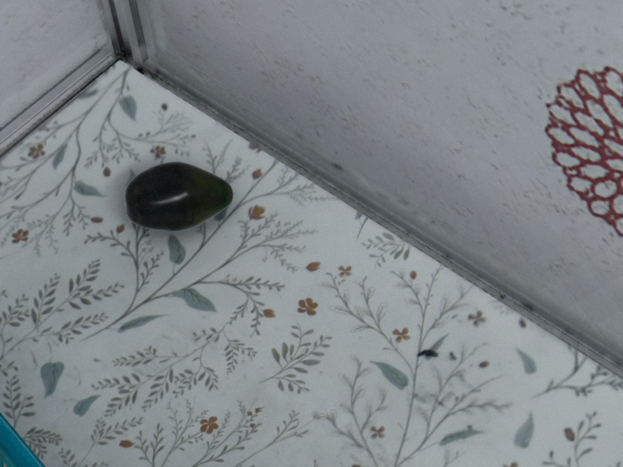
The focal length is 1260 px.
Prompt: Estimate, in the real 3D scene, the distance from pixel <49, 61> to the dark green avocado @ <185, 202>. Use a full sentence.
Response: Going straight from pixel <49, 61> to the dark green avocado @ <185, 202> covers 253 millimetres.

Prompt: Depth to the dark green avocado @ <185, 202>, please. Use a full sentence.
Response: The depth of the dark green avocado @ <185, 202> is 1033 millimetres.

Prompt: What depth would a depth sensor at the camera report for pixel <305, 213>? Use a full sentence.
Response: The scene depth at pixel <305, 213> is 1077 millimetres.

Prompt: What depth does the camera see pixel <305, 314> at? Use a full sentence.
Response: Pixel <305, 314> lies at roughly 1019 millimetres from the camera.

